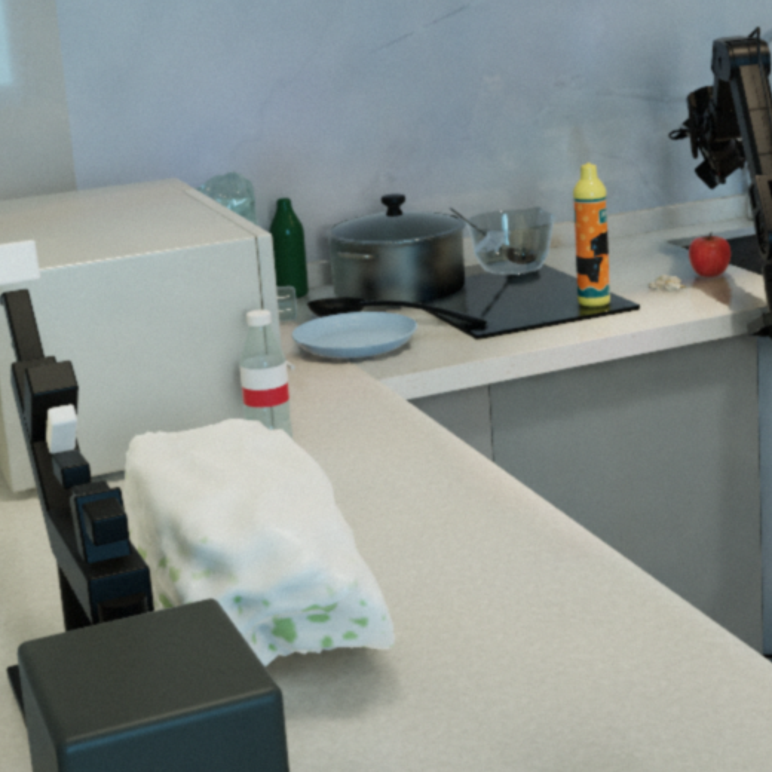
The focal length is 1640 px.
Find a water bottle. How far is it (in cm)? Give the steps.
Location: (272, 403)
Edges: (240, 377), (287, 373)
Span in the image = √((287 − 240)² + (377 − 373)²) = 47 px
Real span ≈ 5.9 cm
Distance from the camera = focal length × real span ÷ span in the image = 1640 × 5.9 ÷ 47 = 205.9 cm
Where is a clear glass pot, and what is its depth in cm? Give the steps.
Location: (509, 244)
Edges: (472, 246), (550, 238)
Span in the image = √((550 − 472)² + (246 − 238)²) = 78 px
Real span ≈ 14.1 cm
Distance from the camera = focal length × real span ÷ span in the image = 1640 × 14.1 ÷ 78 = 296.5 cm
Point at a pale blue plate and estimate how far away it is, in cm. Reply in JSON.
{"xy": [337, 337], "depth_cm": 262.5}
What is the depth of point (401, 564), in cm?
176.8
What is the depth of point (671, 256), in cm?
303.3
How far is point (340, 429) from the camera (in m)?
2.207
